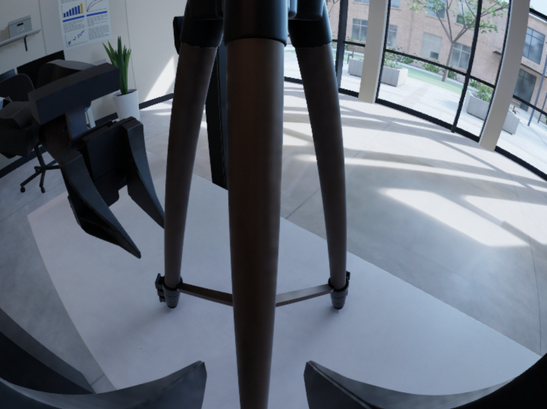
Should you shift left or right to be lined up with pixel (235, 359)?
left
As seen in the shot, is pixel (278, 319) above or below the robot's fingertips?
Above
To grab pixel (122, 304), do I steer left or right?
left
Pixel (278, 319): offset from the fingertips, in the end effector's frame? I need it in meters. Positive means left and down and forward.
-0.033, 0.166, 0.204
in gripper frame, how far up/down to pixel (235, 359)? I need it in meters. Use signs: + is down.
0.185
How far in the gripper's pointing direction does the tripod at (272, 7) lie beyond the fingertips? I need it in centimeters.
0.9
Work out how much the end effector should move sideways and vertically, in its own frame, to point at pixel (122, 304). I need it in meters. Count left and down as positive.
0.208, 0.162
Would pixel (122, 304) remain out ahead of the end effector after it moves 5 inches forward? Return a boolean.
True
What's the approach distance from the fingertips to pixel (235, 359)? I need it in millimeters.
145
